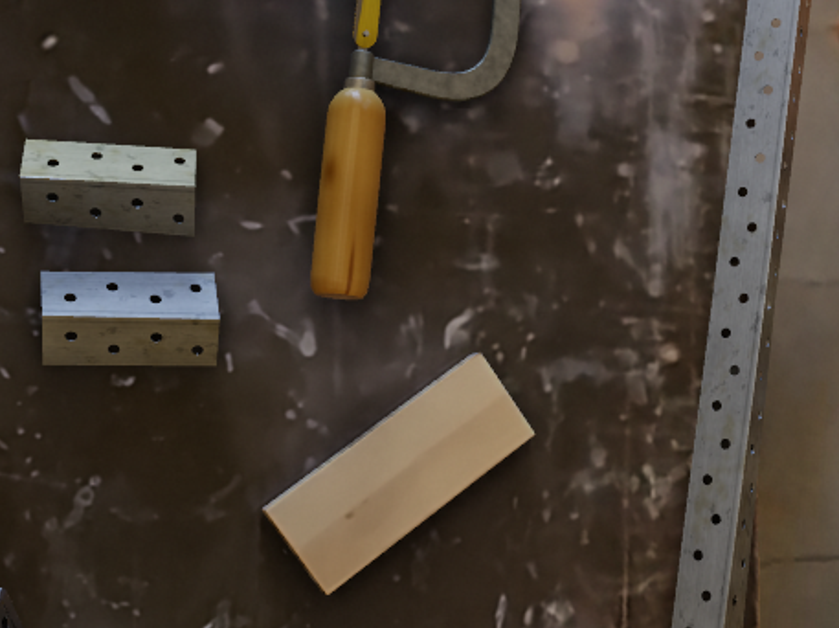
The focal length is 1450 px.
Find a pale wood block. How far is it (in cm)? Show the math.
Position in the image: (469, 399)
Edges: (293, 552), (508, 394)
Size in the image = sqrt((508 - 293)^2 + (552 - 394)^2) = 267 px
Real size: about 13.4 cm
Distance = focal length * real size / size in the image = 1450 * 13.4 / 267 = 72.8 cm
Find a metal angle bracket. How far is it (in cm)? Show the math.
Position in the image: (92, 327)
Edges: (42, 318), (219, 318)
Size in the image = 219 - 42 = 177 px
Real size: about 8.3 cm
Distance = focal length * real size / size in the image = 1450 * 8.3 / 177 = 68.0 cm
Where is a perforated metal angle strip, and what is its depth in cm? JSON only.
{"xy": [760, 269], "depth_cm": 79.7}
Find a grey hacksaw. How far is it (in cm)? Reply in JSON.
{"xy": [338, 195], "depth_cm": 73.1}
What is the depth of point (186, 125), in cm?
74.5
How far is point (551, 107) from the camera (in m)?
0.80
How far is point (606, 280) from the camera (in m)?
0.79
